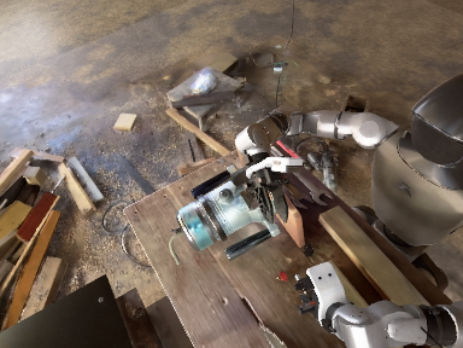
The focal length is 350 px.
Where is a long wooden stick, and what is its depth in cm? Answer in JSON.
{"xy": [217, 146], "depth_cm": 222.1}
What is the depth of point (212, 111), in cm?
247.7
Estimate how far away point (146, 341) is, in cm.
85.6
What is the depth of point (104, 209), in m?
2.091
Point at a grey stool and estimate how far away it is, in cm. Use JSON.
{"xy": [224, 83], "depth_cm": 237.9}
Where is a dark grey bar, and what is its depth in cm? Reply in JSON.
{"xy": [148, 190], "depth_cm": 209.3}
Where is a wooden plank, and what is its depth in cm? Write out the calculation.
Location: (396, 293)
Edges: (361, 271), (382, 252)
Size in the image = sqrt((382 - 361)^2 + (271 - 252)^2) = 28 px
True size ≈ 6.3 cm
Distance from the camera = focal length * true size / size in the image = 350 * 6.3 / 28 = 78.8 cm
